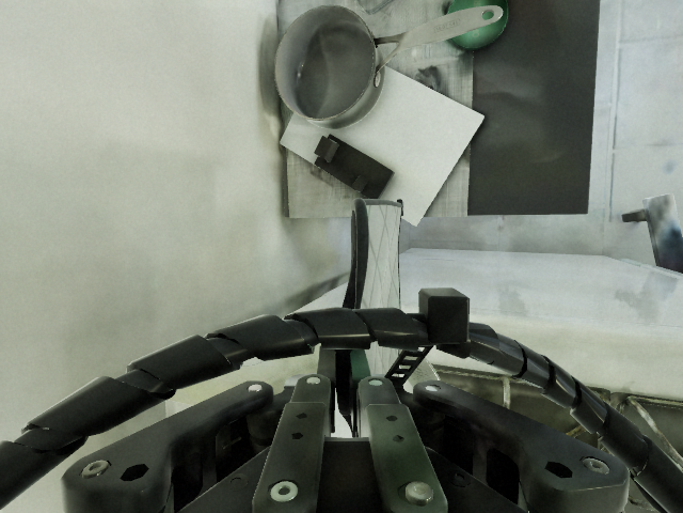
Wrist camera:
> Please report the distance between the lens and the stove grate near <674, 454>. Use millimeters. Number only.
385
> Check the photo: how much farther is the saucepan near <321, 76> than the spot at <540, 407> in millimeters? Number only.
189
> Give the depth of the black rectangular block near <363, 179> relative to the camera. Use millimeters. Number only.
638
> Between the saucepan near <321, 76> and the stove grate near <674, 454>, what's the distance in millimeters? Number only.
696
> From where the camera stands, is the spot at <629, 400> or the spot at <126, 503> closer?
spot at <126, 503>
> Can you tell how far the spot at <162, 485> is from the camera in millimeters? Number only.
83
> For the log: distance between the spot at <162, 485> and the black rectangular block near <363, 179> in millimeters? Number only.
588
